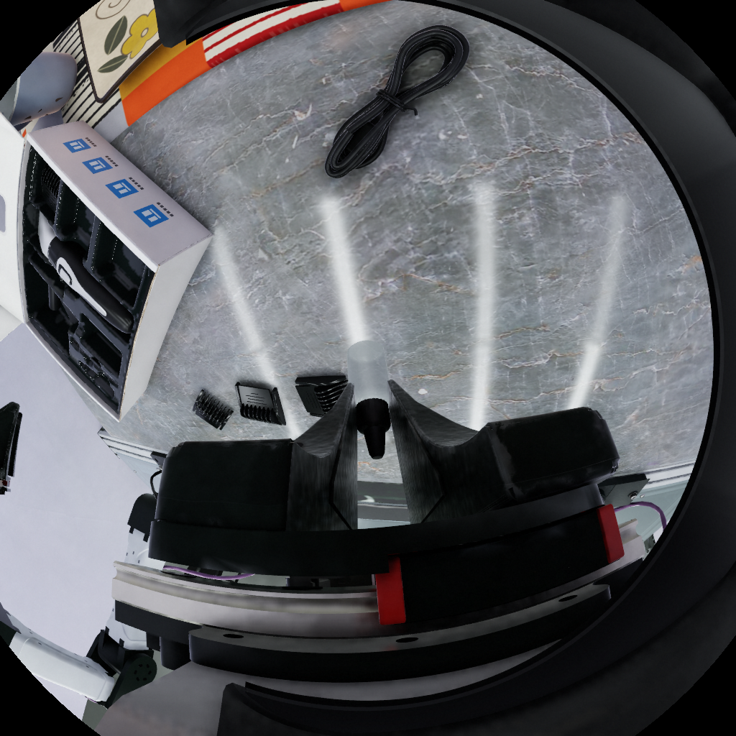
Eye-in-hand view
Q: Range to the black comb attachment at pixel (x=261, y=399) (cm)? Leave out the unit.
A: 29.4
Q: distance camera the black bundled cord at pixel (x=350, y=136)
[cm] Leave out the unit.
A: 13.5
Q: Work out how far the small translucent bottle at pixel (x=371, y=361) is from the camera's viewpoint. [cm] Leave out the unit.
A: 14.8
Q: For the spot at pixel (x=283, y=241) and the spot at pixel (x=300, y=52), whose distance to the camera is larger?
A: spot at pixel (x=283, y=241)
